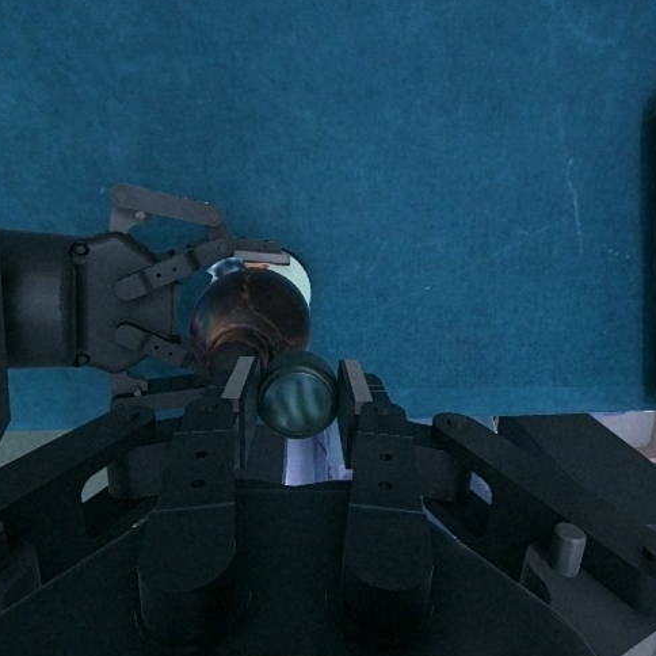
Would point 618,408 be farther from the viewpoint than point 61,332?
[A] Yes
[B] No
A
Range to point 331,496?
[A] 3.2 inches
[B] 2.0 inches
A
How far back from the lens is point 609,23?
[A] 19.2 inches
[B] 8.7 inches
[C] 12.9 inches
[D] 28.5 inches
C
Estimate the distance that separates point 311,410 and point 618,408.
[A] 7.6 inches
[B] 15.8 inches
B
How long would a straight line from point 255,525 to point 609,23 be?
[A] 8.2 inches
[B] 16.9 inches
B
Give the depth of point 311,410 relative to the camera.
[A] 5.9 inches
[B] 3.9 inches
A
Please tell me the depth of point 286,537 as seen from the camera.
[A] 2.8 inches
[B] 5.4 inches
A
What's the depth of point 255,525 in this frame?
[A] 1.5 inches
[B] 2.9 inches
B
